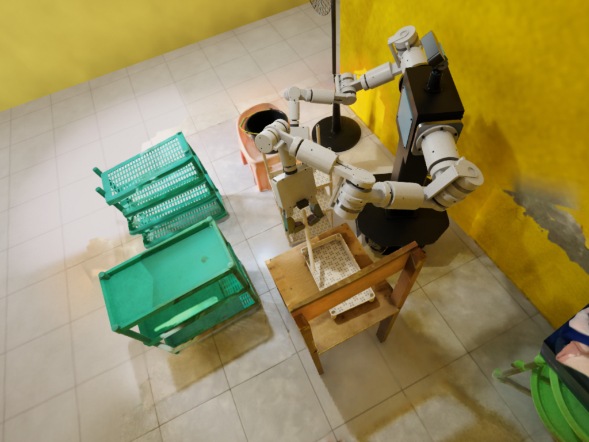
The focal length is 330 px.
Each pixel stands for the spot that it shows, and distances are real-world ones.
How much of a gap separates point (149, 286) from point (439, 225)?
1571mm

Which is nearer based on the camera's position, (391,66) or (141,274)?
(141,274)

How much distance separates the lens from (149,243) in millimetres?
2240

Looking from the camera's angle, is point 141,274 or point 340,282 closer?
point 340,282

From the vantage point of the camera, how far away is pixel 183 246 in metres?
1.62

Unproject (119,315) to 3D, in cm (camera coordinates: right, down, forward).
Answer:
(-78.3, 42.3, 147.6)

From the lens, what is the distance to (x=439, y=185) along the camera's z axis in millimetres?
1109

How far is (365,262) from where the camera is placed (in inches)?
56.59

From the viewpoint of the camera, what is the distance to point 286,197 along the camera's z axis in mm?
1220

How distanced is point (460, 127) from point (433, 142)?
0.12 m

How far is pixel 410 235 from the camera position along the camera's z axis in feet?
6.18

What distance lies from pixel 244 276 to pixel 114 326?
2.074 ft

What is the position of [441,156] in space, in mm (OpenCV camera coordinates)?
(519, -226, 1165)

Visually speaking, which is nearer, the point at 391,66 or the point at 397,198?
the point at 397,198

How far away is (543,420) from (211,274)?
4.963 ft

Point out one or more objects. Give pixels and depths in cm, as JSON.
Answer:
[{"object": "wooden chair", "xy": [338, 330], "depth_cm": 130.3}, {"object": "green slotted rack", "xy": [114, 199], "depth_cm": 181.3}]

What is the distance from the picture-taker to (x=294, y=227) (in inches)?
51.10

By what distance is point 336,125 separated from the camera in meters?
2.59
